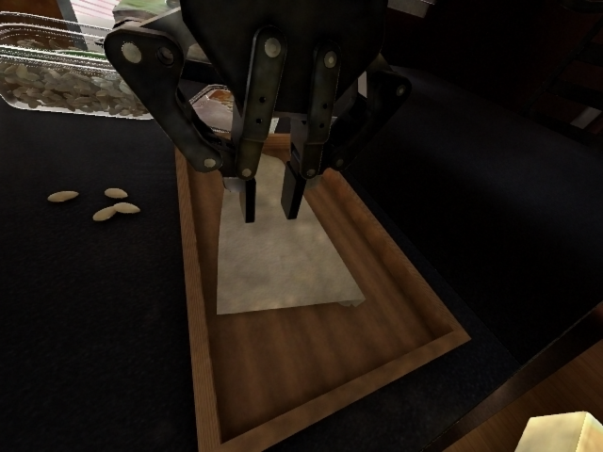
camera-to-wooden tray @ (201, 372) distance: 0.11 m
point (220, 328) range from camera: 0.14 m
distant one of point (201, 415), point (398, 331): point (398, 331)
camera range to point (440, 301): 0.16 m
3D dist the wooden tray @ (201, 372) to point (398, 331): 0.12 m
